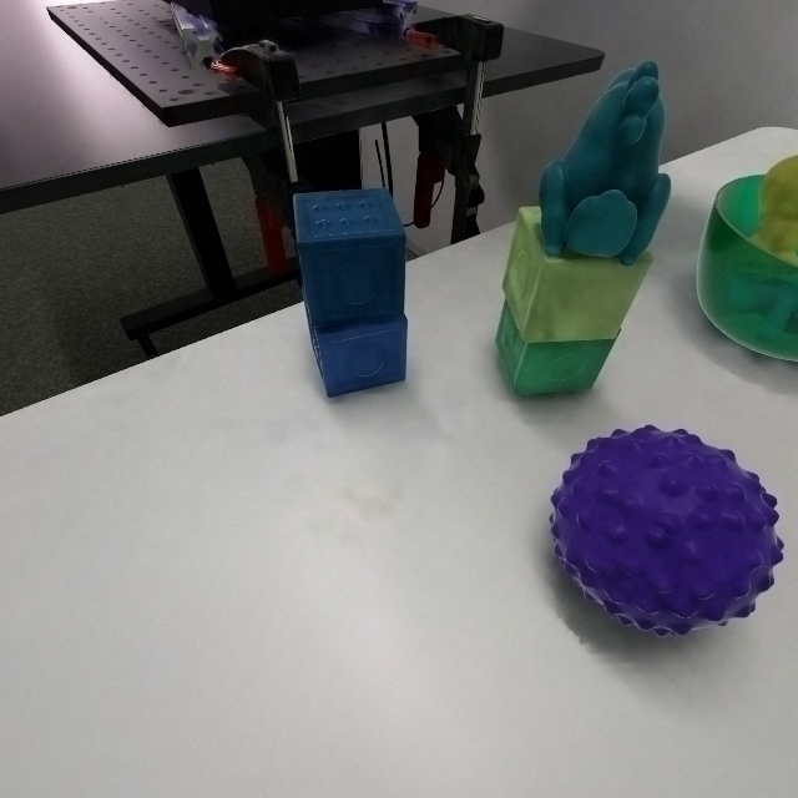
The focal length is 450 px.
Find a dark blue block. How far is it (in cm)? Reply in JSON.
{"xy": [337, 245], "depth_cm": 22.3}
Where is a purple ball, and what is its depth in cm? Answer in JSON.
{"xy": [691, 559], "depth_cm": 15.4}
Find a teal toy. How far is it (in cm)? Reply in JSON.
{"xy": [587, 213], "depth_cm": 19.4}
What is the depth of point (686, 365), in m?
0.32
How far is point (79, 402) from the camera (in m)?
0.29
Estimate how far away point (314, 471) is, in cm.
26.0
